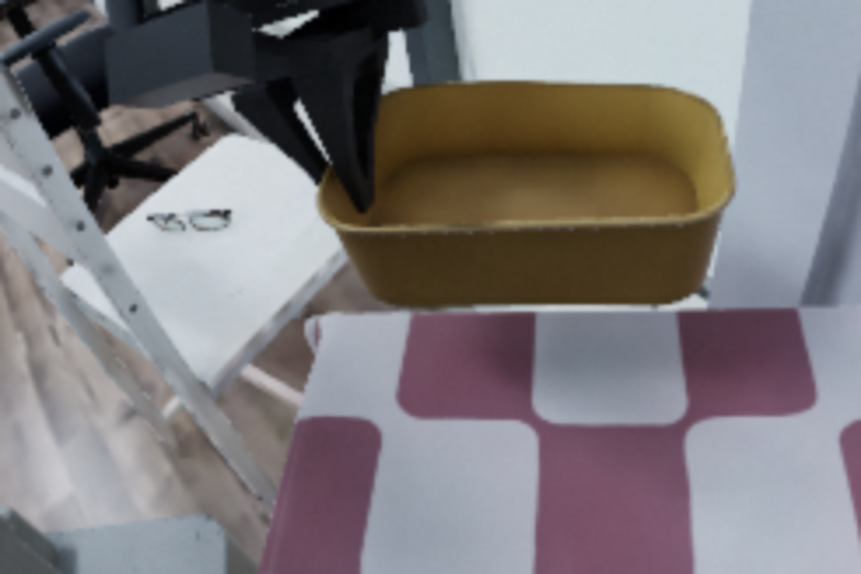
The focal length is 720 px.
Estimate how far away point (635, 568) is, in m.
0.273
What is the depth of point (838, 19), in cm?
47.3
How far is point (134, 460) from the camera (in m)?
1.239
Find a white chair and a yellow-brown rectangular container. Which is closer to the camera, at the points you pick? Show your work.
White chair: pixel (120, 274), depth ≈ 65.9 cm
Yellow-brown rectangular container: pixel (463, 190), depth ≈ 34.4 cm
Compare the depths: 34.4 < 65.9
Closer to the camera: yellow-brown rectangular container
